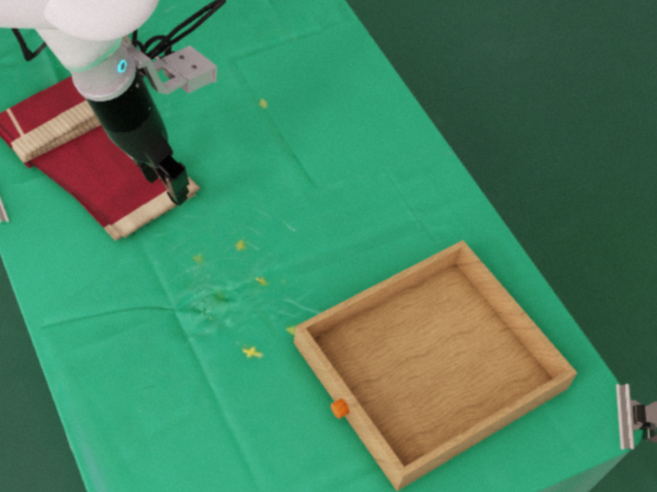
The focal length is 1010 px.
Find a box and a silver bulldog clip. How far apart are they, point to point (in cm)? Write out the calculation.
Box: at (475, 344), depth ≈ 115.5 cm
Silver bulldog clip: at (630, 419), depth ≈ 110.2 cm
Gap across the image ≈ 17.5 cm
Depth gap = 115.5 − 110.2 = 5.3 cm
Straight-line distance = √(gap across the image² + depth gap²) = √(17.5² + 5.3²) = 18.3 cm
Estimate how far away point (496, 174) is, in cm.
220.4
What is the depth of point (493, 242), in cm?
124.5
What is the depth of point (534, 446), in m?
1.088
